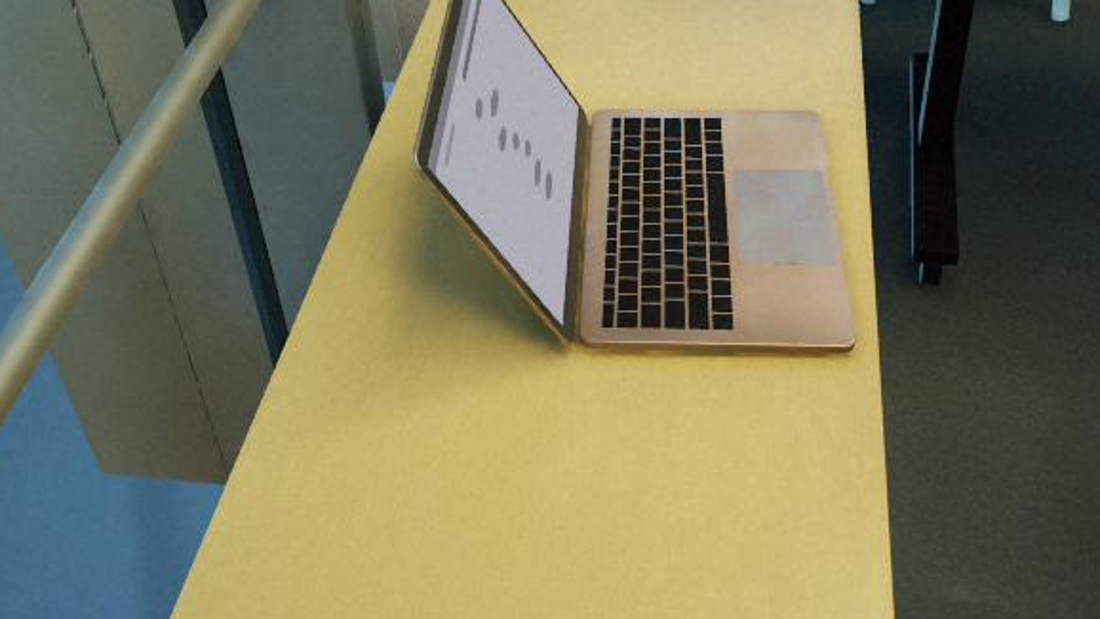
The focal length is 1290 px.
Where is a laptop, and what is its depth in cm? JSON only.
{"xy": [663, 246], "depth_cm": 107.5}
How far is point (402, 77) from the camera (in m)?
1.311
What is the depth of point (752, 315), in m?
1.008
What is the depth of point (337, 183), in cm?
145.2
